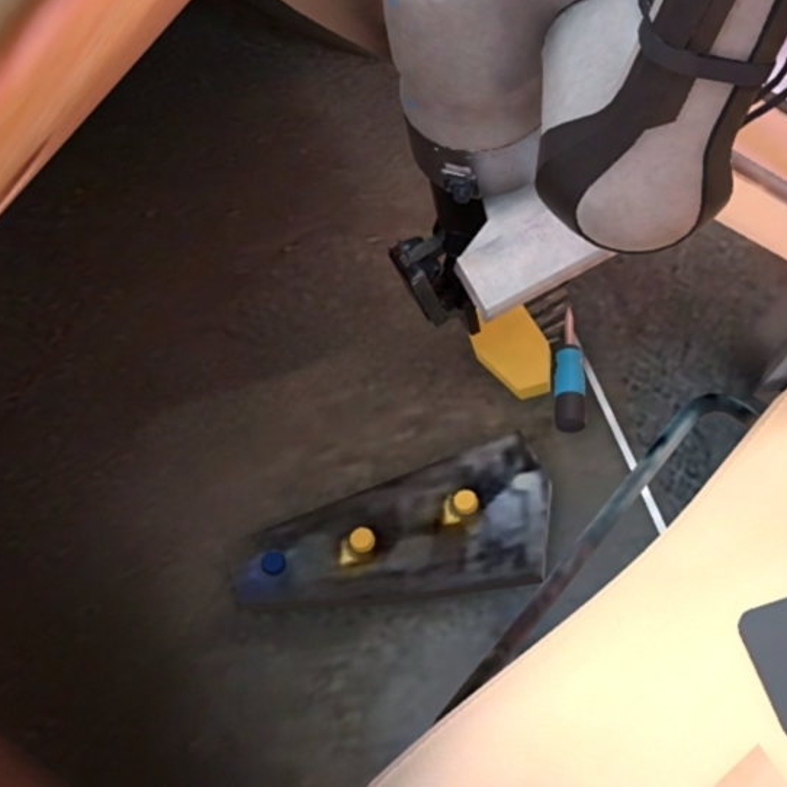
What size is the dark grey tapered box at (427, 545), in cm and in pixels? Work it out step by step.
Real size ≈ 18.7 cm
Edge pixels: (264, 609), (550, 498)
Apparent size = √((550 − 264)² + (609 − 498)²) = 307 px
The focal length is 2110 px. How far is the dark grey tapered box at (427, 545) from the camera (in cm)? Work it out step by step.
Depth = focal length × real size / apparent size = 2110 × 18.7 / 307 = 128.5 cm
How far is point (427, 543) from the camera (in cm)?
129.8
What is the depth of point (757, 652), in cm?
99.9
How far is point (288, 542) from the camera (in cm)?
129.9
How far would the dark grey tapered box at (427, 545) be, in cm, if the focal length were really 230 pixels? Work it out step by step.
Depth = focal length × real size / apparent size = 230 × 18.7 / 307 = 14.0 cm
